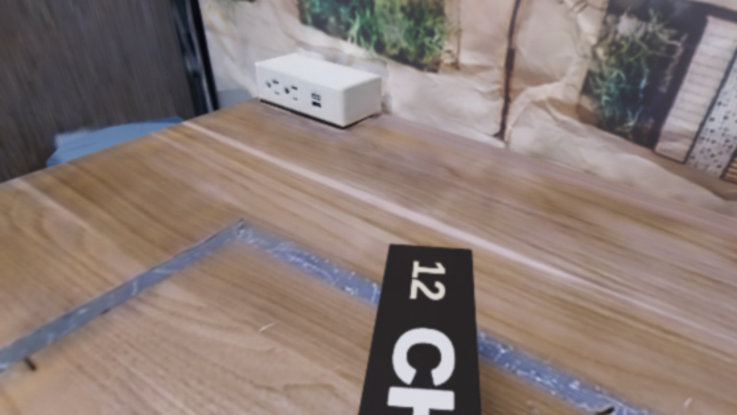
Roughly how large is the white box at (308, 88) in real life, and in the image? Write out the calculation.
Physical size ≈ 15.7 cm
Edge pixels: (254, 73), (381, 108)
Apparent size = √((381 - 254)² + (108 - 73)²) = 132 px
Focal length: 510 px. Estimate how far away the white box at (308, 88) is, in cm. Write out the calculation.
Distance = focal length × physical size / apparent size = 510 × 15.7 / 132 = 60.7 cm
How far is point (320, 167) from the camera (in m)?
0.498
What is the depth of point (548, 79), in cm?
48.3
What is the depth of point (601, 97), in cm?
45.9
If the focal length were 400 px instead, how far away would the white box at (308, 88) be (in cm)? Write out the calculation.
Distance = focal length × physical size / apparent size = 400 × 15.7 / 132 = 47.6 cm
